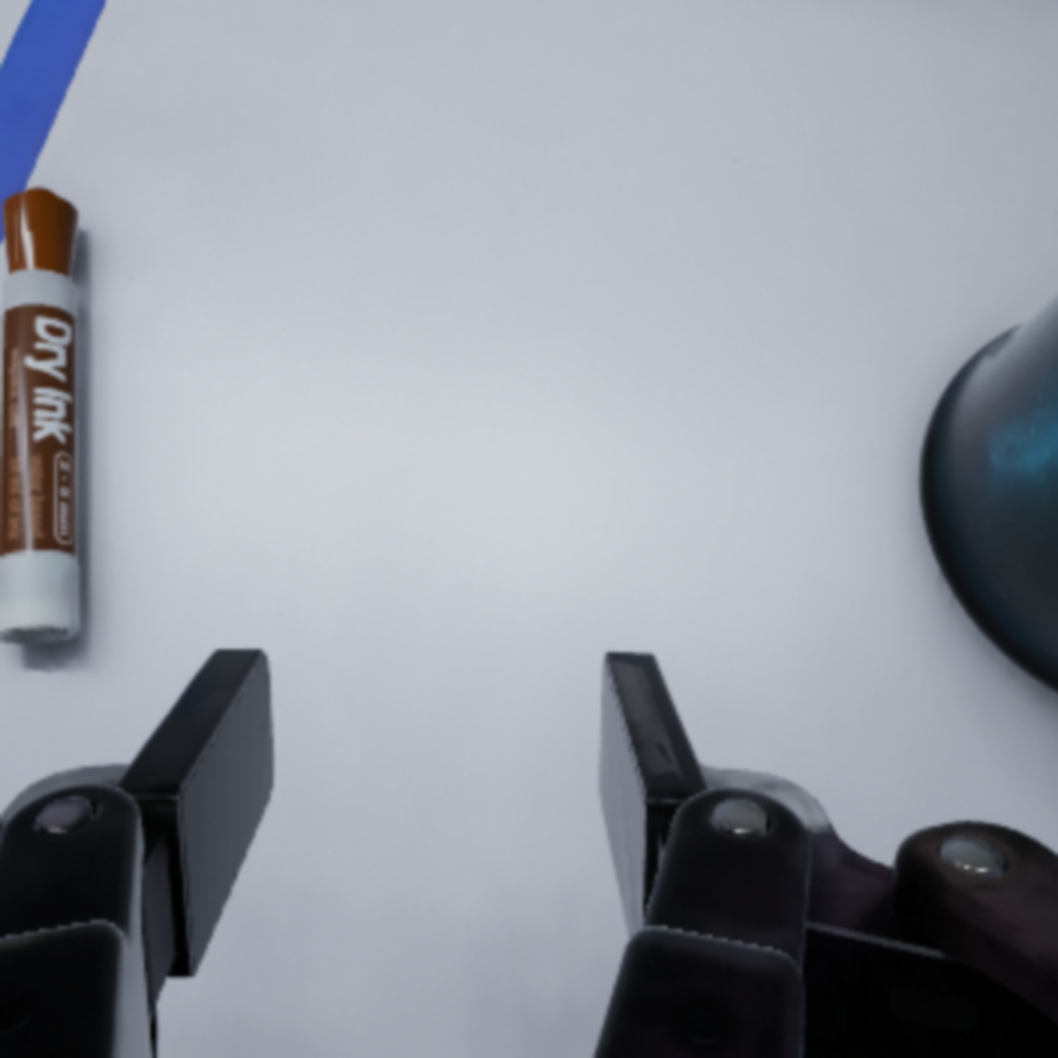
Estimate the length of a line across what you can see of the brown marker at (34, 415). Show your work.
Actual span ≈ 9.2 cm
Opposite edges: (34, 270), (34, 642)
Apparent span = 642 - 270 = 372 px
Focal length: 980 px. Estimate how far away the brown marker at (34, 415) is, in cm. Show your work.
Distance = focal length * actual span / apparent span = 980 * 9.2 / 372 = 24.2 cm
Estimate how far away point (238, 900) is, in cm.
20.9
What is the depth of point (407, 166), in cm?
27.5
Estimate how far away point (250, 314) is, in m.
0.26
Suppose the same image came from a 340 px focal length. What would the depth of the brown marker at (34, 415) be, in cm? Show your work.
Distance = focal length * actual span / apparent span = 340 * 9.2 / 372 = 8.4 cm
